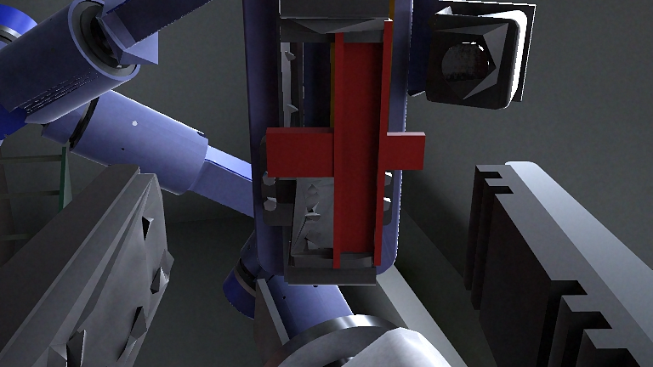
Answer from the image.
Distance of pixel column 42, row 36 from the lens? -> About 0.402 metres
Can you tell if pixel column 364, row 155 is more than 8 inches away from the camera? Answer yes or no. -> No
